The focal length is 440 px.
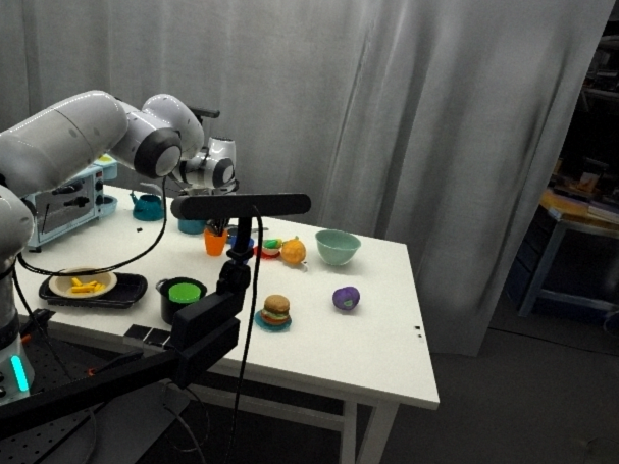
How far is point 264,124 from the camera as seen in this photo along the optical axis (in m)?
1.923

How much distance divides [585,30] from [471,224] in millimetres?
947

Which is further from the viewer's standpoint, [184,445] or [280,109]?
[280,109]

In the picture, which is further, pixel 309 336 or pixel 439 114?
pixel 439 114

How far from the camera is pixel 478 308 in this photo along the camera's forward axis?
2.406 meters

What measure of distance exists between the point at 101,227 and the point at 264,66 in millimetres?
914

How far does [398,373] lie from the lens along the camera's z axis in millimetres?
1095

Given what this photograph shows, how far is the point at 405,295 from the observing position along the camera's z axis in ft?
4.813

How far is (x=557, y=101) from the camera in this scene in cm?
194.9

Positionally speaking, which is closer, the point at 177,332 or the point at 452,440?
the point at 177,332

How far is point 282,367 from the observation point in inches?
41.26

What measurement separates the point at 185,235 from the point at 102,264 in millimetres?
335

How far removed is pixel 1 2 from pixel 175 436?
190.9 cm

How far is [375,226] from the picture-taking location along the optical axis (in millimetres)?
2126

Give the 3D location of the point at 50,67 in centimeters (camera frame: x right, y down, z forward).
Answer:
(-113.1, -71.7, 193.6)

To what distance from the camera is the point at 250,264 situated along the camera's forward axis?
1.485 meters

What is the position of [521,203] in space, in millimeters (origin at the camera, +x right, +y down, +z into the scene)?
(1037, -140, 2139)

